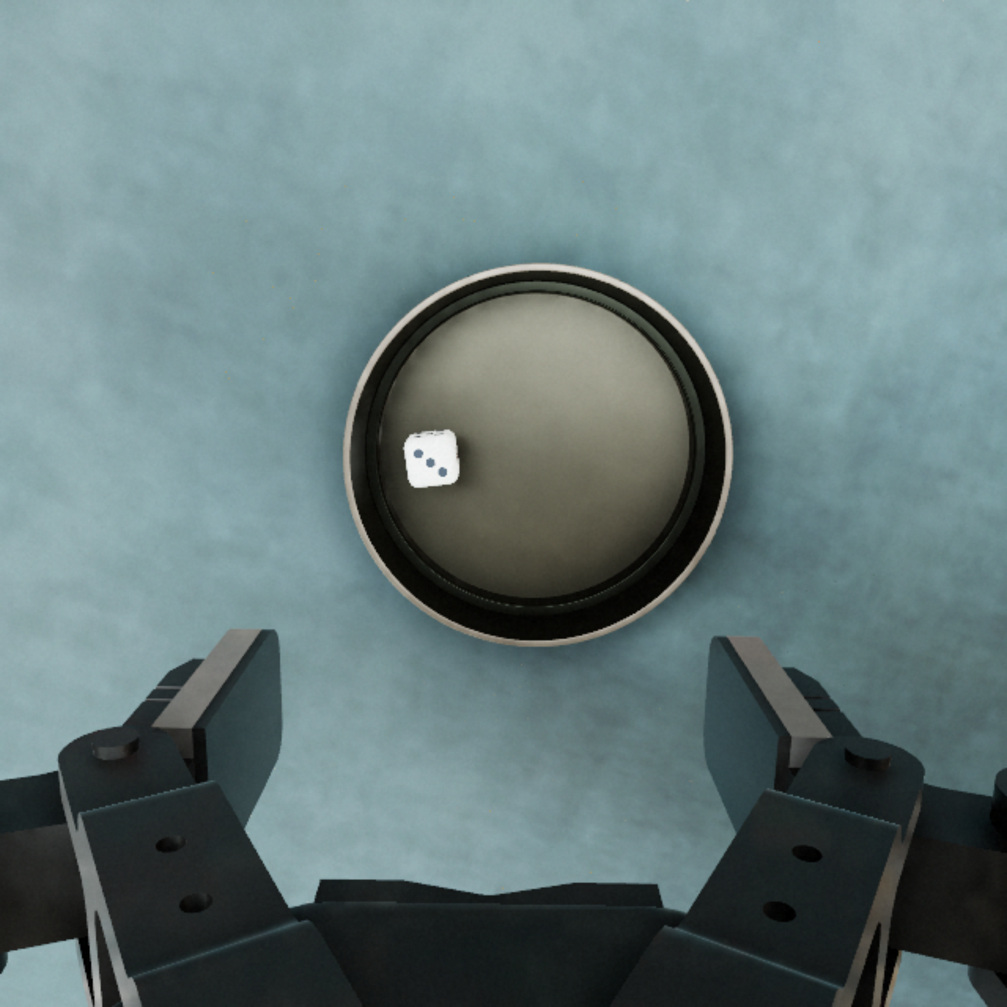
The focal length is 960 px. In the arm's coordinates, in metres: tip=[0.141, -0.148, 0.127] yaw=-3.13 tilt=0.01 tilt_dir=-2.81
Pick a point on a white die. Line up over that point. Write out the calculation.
White die: pixel (435, 457)
Going straight down, the gripper lands at: (495, 560)
Error right in the image ≈ -0.014 m
Error up in the image ≈ 0.027 m
Image right, in the arm's axes = (cos(yaw), sin(yaw)) = (cos(-3.13), sin(-3.13)) = (-1.000, -0.012)
Image up, in the arm's axes = (-sin(yaw), cos(yaw)) = (0.012, -1.000)
Move = error right × image right + error up × image up = -0.014 × (-1.000, -0.012) + 0.027 × (0.012, -1.000) = (0.014, -0.027) m
Target = tip + move = (0.141, -0.148) + (0.014, -0.027) = (0.155, -0.175) m
Distance to move = √(0.014² + (-0.027)²) = 0.030 m
Lined up before the move (within 0.02 m)? 0.030 ≥ 0.02, so no
